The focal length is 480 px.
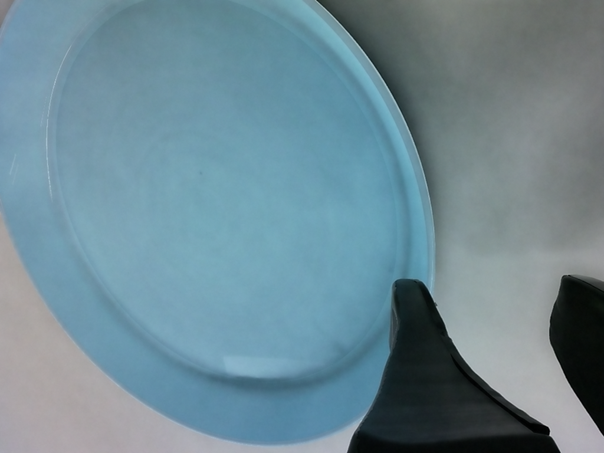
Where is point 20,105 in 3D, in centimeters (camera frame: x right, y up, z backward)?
(-11.2, 4.8, -19.3)

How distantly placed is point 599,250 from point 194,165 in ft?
0.435

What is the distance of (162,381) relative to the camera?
0.219 meters

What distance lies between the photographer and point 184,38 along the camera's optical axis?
16.1 centimetres

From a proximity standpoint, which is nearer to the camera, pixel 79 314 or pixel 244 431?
pixel 244 431

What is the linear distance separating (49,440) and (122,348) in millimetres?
150

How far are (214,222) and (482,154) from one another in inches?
3.86

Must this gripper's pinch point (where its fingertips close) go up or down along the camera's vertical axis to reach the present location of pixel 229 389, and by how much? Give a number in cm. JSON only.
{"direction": "down", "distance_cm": 5.1}

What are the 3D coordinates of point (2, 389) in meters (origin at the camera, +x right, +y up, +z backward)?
(-0.198, -0.108, -0.321)

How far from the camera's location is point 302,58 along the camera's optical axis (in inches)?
5.73

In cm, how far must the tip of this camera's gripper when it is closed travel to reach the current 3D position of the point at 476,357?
4.6

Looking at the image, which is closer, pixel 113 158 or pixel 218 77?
pixel 218 77

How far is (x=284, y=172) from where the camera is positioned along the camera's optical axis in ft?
0.534

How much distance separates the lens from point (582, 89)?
120mm

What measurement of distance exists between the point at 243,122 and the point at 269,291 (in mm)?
64

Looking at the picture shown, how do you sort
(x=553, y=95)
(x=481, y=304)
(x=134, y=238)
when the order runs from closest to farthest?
(x=553, y=95), (x=481, y=304), (x=134, y=238)

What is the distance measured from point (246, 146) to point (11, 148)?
0.107 meters

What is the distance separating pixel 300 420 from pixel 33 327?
177 millimetres

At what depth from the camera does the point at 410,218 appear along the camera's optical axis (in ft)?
0.481

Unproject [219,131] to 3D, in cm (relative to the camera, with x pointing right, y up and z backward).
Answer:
(-2.9, 3.3, -16.8)

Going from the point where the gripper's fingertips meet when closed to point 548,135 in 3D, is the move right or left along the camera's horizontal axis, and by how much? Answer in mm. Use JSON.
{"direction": "right", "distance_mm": 19}

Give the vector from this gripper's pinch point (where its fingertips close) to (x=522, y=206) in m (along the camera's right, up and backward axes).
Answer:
(0.016, 0.026, -0.015)

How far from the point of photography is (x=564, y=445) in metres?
0.158

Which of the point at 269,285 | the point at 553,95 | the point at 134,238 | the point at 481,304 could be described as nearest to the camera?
the point at 553,95

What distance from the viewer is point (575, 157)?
4.97 inches

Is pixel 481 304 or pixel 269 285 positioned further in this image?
pixel 269 285

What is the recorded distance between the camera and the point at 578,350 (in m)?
0.109
